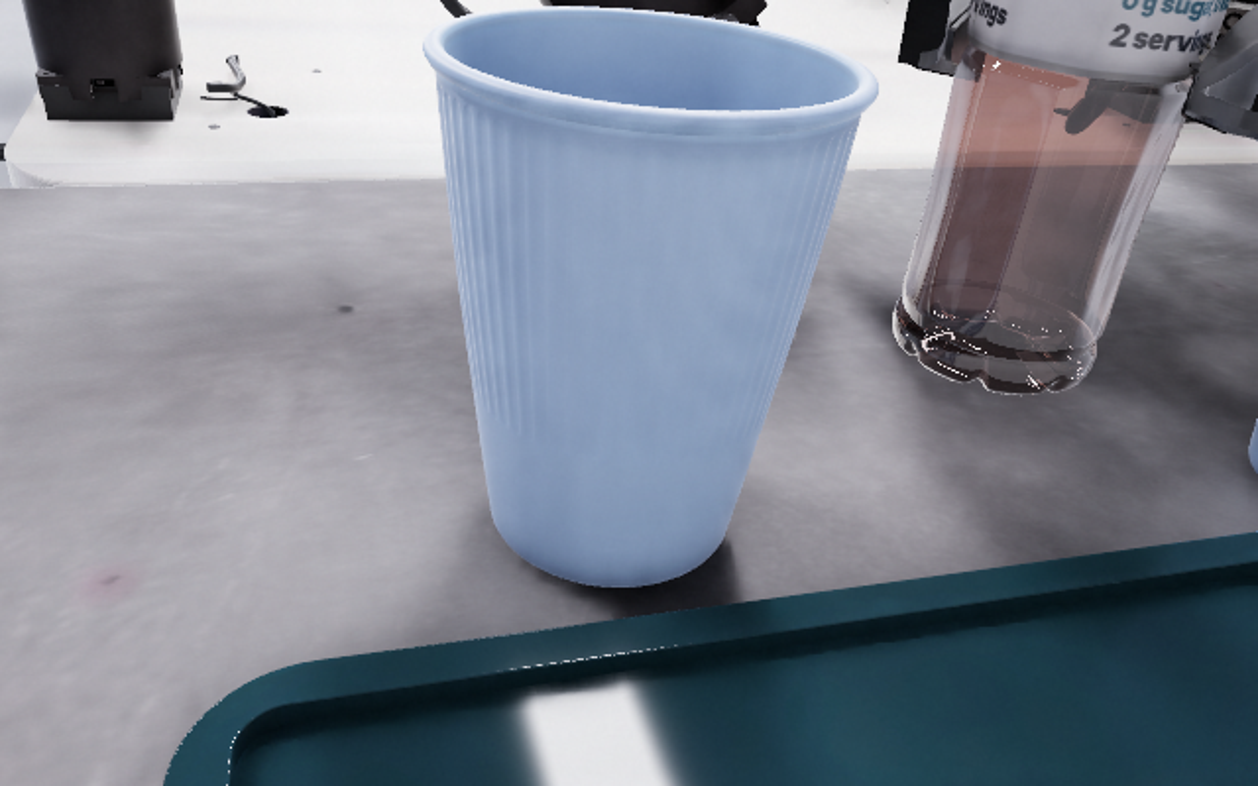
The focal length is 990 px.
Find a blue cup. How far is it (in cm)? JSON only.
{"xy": [596, 321], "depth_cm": 17.3}
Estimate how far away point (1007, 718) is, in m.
0.19
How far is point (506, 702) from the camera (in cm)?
18.2
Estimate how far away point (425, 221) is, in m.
0.39
